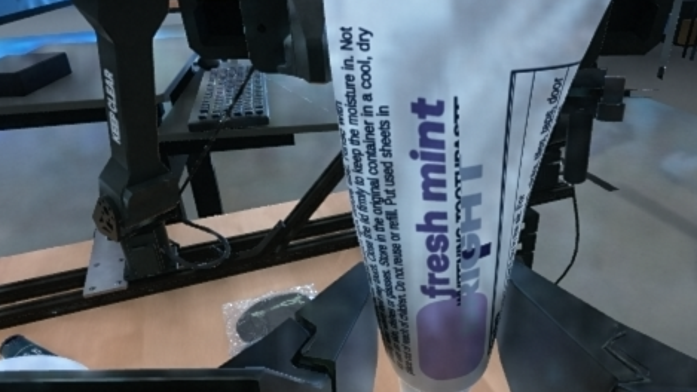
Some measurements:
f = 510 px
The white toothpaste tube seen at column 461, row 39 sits 0.061 m from the camera.
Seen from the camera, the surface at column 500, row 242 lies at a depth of 0.079 m.
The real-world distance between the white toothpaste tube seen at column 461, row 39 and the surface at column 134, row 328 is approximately 0.638 m.
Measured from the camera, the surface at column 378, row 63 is 0.063 m away.
